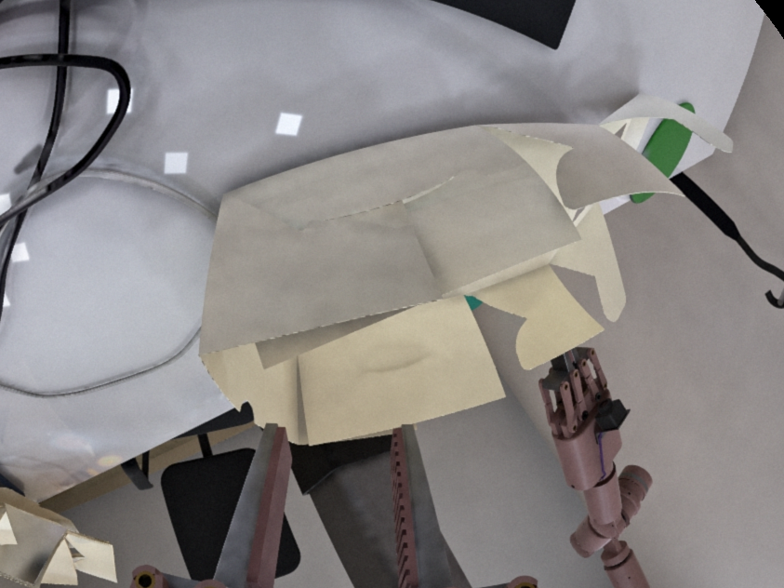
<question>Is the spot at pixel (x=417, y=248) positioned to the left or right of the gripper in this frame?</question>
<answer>right</answer>
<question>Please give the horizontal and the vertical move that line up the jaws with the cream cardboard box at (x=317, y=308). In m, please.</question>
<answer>left by 0.005 m; up by 0.053 m</answer>
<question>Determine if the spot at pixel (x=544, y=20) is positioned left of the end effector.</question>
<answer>no</answer>
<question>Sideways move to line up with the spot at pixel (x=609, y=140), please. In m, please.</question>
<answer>right by 0.134 m</answer>
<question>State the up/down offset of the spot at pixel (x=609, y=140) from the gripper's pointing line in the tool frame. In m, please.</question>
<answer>up by 0.114 m</answer>
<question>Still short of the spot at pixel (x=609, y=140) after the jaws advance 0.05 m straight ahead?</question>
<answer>yes</answer>
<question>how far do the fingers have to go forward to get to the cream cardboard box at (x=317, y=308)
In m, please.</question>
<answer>0.005 m</answer>
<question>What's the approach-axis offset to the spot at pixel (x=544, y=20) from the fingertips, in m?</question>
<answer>0.098 m</answer>
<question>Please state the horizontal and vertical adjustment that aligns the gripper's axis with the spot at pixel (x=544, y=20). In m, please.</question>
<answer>right by 0.103 m; up by 0.175 m</answer>
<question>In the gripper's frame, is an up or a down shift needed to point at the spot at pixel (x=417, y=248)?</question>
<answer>up</answer>
